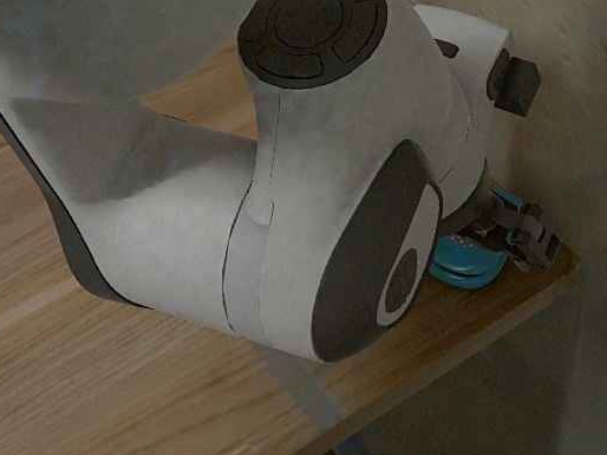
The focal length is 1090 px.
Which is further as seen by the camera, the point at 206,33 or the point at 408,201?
the point at 408,201

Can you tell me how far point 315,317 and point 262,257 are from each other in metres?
0.036

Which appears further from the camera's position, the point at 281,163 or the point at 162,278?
the point at 162,278

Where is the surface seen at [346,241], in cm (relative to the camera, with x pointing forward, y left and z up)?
(48.0, -1.9, -0.6)

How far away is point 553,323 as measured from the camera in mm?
870

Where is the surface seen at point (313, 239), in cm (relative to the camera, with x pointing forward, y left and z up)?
(47.9, -0.4, -0.5)

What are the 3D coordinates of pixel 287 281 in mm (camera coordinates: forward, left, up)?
(483, 7, -24)

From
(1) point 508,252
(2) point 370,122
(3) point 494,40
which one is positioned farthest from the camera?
(1) point 508,252

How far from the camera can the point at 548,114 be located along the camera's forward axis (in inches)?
28.32

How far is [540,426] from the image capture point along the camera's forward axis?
3.279 ft

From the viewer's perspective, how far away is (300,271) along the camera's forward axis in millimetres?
480

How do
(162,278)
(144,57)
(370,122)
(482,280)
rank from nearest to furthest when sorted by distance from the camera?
1. (144,57)
2. (370,122)
3. (162,278)
4. (482,280)

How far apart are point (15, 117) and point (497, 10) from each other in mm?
379

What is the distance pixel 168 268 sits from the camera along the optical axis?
51.3cm

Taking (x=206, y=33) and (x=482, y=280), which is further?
(x=482, y=280)

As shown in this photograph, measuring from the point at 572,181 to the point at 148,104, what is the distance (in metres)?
0.388

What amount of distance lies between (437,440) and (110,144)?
0.890 meters

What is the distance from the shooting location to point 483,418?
3.686 ft

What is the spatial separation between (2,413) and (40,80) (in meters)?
0.472

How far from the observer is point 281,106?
47.3cm

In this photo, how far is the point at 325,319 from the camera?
48.5cm

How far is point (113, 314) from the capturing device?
2.640ft

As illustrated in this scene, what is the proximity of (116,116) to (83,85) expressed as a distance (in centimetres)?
15.7
